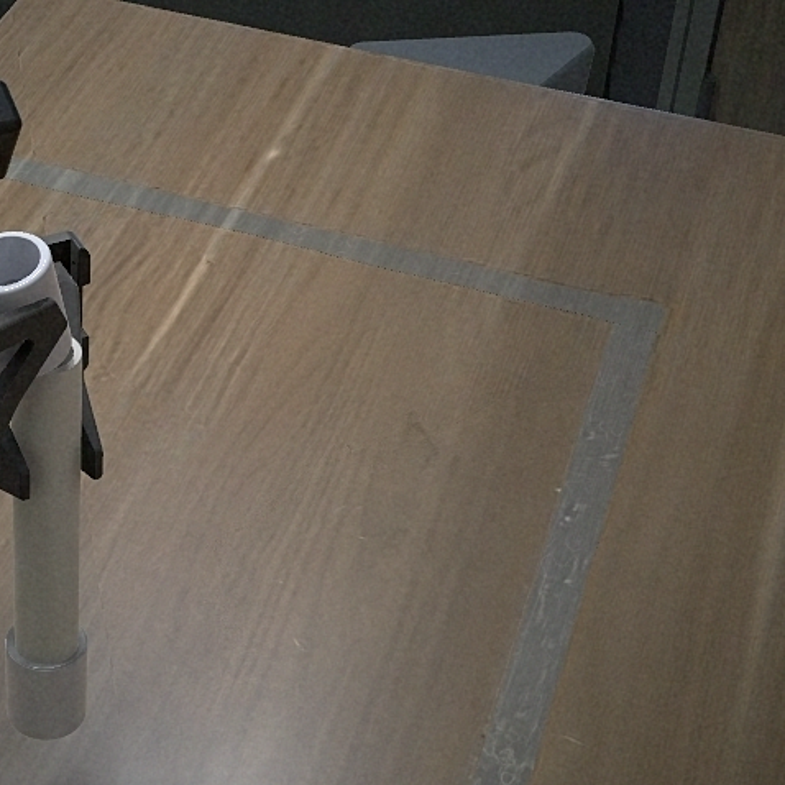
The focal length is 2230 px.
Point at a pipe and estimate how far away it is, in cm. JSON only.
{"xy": [50, 639], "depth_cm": 88.4}
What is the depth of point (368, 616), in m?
1.052
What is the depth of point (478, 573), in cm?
107.6
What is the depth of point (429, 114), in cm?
140.3
